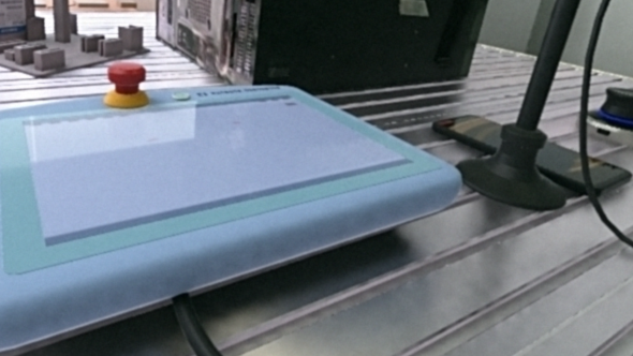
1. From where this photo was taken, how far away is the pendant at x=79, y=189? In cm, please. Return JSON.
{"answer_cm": 20.2}
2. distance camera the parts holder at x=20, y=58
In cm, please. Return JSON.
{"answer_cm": 46.8}
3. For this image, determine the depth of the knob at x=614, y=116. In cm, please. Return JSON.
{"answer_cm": 56.5}
